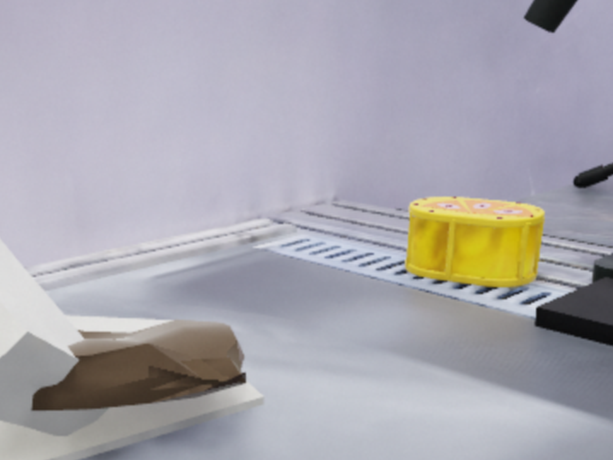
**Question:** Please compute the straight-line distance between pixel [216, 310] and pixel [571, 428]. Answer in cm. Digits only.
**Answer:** 16.0

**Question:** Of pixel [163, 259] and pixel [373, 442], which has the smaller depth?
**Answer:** pixel [373, 442]

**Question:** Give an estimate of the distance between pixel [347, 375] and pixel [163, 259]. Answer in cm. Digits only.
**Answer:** 16.7

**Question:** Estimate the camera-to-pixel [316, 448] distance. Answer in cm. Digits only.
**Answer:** 26.4

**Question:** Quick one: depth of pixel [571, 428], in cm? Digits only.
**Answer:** 28.0

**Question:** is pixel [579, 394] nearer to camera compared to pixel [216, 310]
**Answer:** yes

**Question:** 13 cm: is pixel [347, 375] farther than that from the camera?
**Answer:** yes

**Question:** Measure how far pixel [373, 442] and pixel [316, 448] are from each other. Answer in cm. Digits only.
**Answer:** 1.7

